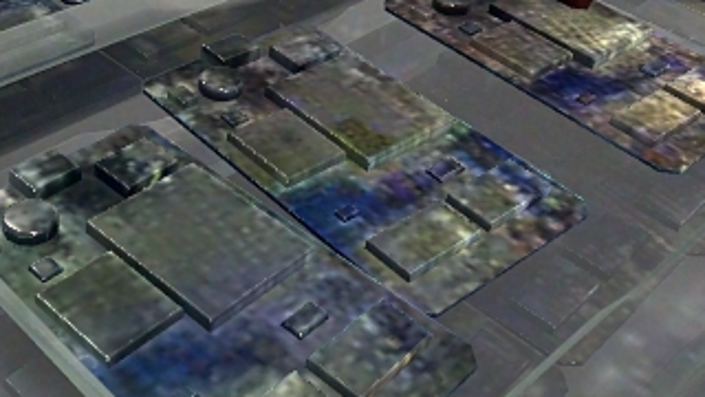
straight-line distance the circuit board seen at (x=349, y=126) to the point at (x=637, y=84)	2.1in
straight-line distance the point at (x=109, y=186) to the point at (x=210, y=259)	0.8in
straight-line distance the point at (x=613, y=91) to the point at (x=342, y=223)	2.3in
